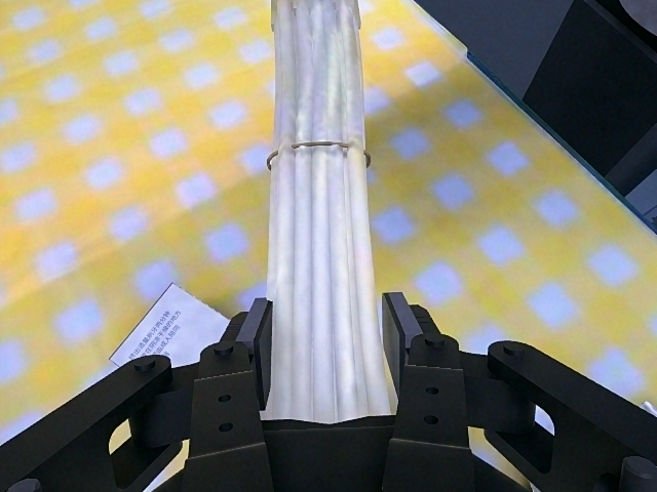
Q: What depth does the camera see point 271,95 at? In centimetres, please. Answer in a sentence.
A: Point 271,95 sits 37.4 centimetres from the camera.
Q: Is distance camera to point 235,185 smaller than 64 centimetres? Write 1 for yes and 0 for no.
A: 1
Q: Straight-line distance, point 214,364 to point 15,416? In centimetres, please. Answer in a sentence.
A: distance from point 214,364 to point 15,416 is roughly 24.0 centimetres
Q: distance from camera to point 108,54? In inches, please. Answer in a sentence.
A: In camera coordinates, point 108,54 has a depth of 15.7 inches.
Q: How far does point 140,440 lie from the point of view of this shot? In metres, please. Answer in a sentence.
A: From the viewpoint of this photo, point 140,440 is 0.107 metres away.
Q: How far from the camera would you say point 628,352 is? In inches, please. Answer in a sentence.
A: The z-distance from the camera to point 628,352 is 10.9 inches.
